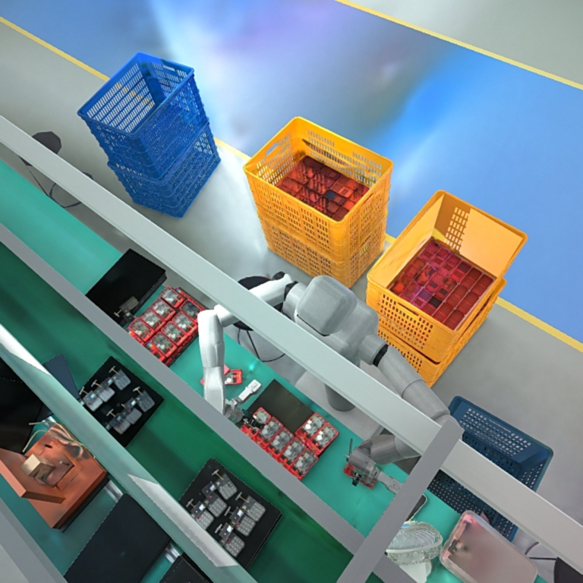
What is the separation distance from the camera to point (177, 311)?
2.258 meters

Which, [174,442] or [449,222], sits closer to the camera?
[174,442]

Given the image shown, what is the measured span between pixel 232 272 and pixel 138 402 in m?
1.336

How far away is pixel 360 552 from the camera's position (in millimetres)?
888

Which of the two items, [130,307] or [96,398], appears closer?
[96,398]

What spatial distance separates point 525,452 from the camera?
2331 millimetres

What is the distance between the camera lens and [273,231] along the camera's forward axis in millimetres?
3016

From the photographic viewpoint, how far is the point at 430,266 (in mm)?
2619

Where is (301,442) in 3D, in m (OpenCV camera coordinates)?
(0.040, 0.592, 1.920)

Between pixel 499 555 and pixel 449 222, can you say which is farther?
pixel 449 222

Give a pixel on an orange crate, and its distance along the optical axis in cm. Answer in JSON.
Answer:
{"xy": [434, 351], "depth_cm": 231.7}

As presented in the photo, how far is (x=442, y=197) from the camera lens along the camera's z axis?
2393 mm

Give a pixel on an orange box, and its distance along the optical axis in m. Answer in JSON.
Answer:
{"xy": [49, 462], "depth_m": 1.881}

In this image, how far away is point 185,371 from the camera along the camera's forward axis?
2.154m

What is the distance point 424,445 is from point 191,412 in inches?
50.87

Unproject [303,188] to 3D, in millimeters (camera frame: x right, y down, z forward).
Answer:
(68, -597, 2839)

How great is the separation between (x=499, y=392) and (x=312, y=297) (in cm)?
171.4

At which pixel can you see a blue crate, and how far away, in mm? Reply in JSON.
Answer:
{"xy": [534, 450], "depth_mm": 2241}

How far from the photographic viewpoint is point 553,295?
2912mm

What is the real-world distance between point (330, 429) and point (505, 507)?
1044mm
